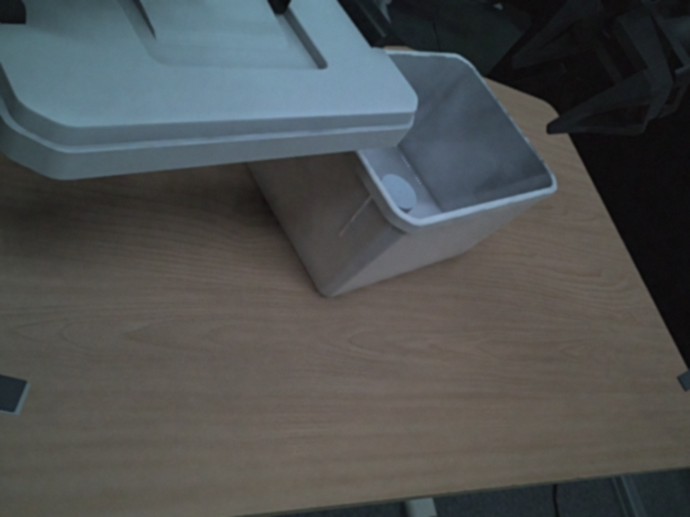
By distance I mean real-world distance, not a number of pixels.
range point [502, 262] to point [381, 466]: 315 mm
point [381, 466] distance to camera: 448 mm
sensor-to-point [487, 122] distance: 598 mm
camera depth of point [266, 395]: 430 mm
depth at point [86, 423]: 358 mm
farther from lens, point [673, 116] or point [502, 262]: point [673, 116]
